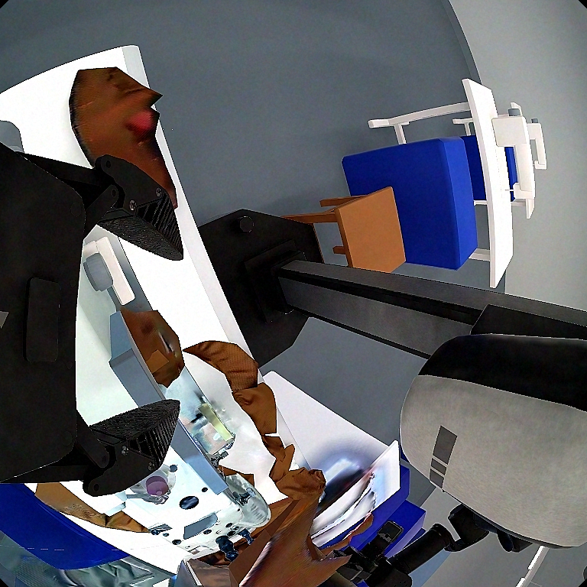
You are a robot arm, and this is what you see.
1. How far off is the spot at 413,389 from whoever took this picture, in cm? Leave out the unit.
31.0
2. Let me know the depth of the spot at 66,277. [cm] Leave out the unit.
6.2
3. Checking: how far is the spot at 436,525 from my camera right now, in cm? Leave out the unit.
50.5
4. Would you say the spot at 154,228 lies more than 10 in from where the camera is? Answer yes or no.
No
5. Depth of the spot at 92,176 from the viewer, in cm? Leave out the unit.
8.6
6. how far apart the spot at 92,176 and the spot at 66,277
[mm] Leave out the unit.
51
